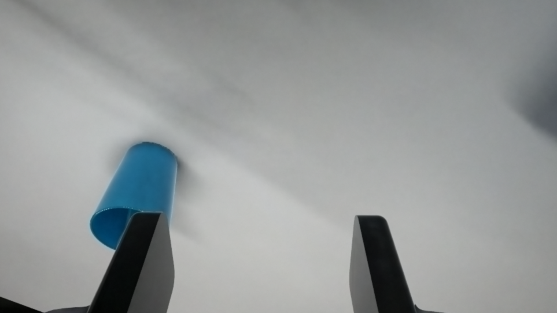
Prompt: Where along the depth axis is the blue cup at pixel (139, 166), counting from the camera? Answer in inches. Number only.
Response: 10.6

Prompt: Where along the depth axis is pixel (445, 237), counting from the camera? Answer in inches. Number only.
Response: 13.4

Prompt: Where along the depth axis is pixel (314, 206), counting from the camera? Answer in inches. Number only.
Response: 12.7

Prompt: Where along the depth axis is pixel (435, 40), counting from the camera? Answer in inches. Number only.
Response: 9.3

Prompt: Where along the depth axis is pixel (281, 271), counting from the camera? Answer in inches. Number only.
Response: 14.8

